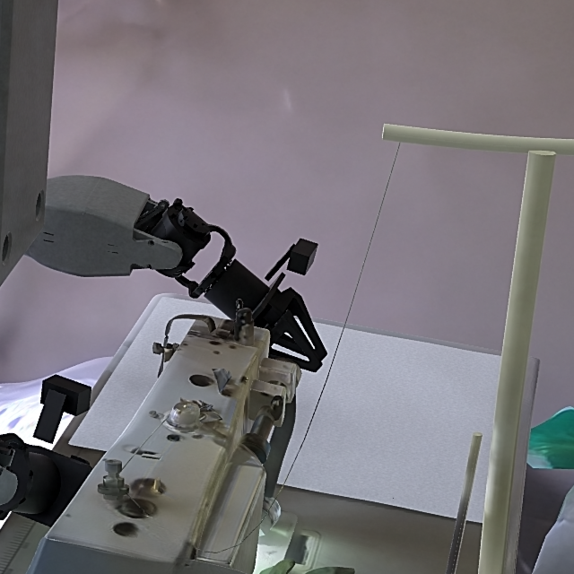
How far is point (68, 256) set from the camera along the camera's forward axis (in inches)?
77.15

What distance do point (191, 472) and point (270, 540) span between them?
0.355 meters

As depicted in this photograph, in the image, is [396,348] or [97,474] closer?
[97,474]

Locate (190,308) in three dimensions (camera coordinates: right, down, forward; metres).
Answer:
(-0.128, 0.028, 2.288)

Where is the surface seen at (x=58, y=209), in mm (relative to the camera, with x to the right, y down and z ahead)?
(-257, -87, 1935)

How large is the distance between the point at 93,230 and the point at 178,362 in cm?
34.1

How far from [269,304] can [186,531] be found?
598mm

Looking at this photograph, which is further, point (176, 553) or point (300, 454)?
point (300, 454)

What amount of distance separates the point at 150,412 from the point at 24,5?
38.2cm

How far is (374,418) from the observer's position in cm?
205.5

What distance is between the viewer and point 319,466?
1.936 meters

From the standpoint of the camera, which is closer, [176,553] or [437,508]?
[176,553]

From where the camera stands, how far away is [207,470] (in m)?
1.469

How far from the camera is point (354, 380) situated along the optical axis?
84.39 inches

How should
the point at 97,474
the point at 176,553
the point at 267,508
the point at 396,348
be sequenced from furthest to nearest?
1. the point at 396,348
2. the point at 267,508
3. the point at 97,474
4. the point at 176,553

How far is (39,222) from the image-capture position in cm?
173.7

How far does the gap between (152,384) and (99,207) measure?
25.2cm

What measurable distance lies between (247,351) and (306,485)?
0.866 feet

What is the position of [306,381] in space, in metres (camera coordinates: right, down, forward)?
(0.024, 0.117, 2.128)

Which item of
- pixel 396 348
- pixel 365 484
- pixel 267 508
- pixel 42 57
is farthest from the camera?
pixel 396 348

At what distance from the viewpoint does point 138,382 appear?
2.073 meters

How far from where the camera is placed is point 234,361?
5.465ft

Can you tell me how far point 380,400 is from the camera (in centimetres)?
210.2
